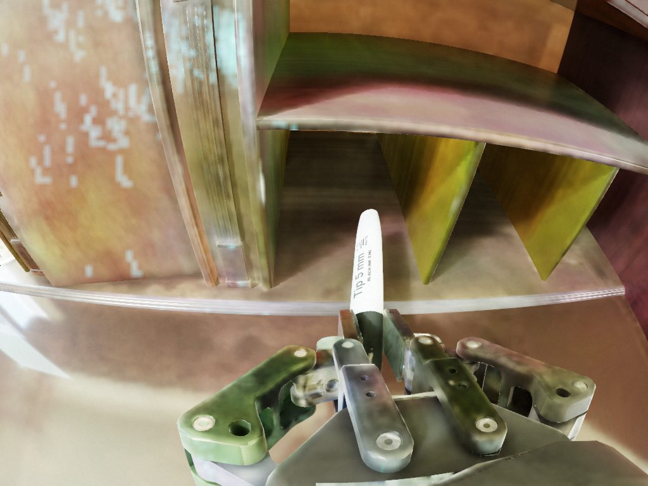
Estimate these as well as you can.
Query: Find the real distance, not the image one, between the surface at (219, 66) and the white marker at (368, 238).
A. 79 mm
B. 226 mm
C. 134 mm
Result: C. 134 mm
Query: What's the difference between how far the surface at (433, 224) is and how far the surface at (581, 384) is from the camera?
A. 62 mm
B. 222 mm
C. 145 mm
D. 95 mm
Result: C. 145 mm
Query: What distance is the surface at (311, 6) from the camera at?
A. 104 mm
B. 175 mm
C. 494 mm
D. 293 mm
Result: D. 293 mm
